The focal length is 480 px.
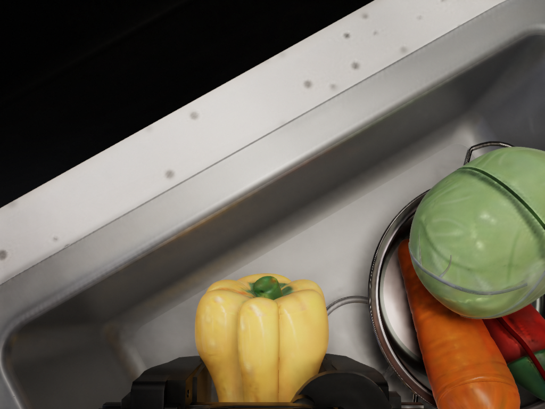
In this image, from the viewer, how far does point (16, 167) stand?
0.396 m

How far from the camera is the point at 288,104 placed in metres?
0.176

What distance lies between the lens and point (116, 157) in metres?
0.172

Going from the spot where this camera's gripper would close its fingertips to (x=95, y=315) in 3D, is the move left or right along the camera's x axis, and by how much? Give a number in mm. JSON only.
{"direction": "left", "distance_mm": 71}

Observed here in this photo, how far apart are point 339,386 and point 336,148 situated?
0.083m

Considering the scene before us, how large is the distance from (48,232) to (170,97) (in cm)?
29.3

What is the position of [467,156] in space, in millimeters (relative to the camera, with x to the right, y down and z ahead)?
(84, -21, 208)

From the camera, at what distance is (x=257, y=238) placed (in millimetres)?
231

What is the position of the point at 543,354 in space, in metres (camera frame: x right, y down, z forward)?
(0.105, 0.058, 0.187)

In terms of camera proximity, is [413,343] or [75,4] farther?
[75,4]

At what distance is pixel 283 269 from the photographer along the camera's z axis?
0.233 m

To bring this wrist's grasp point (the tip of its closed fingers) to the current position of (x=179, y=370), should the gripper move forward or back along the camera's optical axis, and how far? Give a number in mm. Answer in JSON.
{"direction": "back", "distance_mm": 32}

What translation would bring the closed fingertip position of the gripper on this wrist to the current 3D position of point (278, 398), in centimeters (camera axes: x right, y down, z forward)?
(0.5, -0.5, -2.5)

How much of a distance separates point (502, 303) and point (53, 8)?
1.038 ft

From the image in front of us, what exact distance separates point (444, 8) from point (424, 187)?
0.088m

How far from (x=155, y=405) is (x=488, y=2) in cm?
18.4

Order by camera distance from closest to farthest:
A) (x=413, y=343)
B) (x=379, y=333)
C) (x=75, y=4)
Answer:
(x=379, y=333), (x=413, y=343), (x=75, y=4)

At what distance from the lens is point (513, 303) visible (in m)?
0.167

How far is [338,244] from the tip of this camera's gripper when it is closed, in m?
0.077

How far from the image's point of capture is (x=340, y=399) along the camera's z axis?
135mm

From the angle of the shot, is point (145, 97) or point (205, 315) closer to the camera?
point (205, 315)

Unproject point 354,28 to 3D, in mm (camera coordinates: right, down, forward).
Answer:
(31, -66, 181)

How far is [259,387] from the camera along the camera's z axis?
16.0cm

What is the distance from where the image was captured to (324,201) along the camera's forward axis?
0.770 feet

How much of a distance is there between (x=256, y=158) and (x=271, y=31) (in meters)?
0.299

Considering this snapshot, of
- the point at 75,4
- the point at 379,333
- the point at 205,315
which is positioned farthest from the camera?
the point at 75,4

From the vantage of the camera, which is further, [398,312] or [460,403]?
[398,312]
